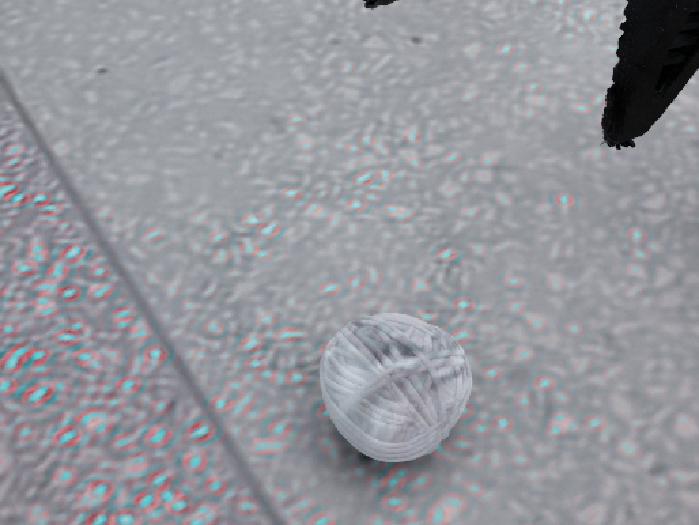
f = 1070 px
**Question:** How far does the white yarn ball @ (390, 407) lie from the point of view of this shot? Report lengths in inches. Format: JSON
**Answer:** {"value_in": 19.9}

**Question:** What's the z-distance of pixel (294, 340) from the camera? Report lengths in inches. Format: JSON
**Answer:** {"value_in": 23.9}

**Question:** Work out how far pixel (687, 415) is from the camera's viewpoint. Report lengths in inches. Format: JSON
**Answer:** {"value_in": 21.8}

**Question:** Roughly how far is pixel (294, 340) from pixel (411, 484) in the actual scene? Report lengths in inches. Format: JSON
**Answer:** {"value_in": 4.5}

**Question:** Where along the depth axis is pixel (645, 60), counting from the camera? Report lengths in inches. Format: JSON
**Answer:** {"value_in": 10.2}

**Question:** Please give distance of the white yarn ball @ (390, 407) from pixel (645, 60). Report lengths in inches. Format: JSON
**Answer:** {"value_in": 11.0}

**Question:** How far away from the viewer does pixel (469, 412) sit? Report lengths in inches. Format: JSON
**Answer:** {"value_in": 22.4}

